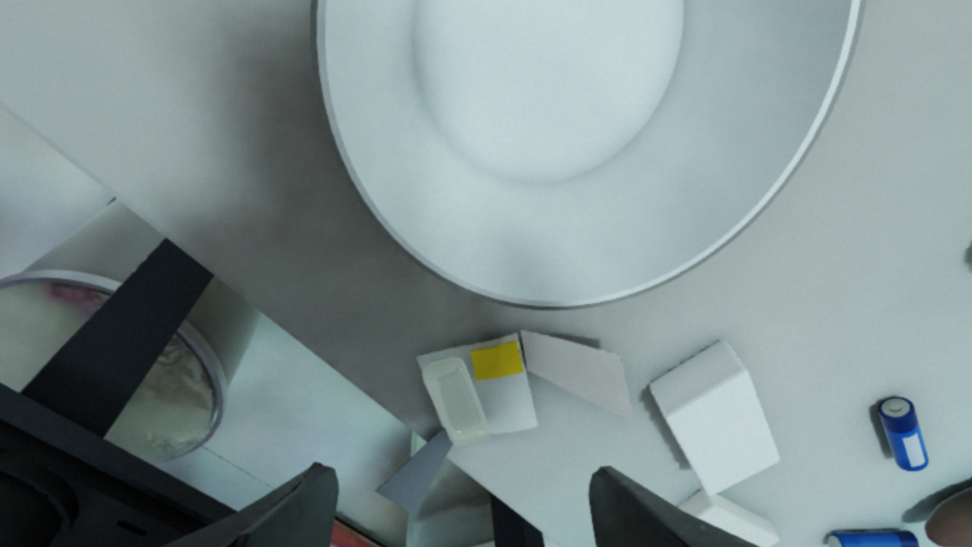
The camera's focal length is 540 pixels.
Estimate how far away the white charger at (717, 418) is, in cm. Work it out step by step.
Real size ~ 3.8 cm
Endpoints: (677, 441), (757, 396)
Size in the image = sqrt((757 - 677)**2 + (441 - 396)**2) = 92 px
Depth = focal length * real size / size in the image = 540 * 3.8 / 92 = 22.3 cm
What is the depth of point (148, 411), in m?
0.59
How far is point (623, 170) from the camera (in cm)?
18.1
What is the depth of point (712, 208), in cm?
15.2
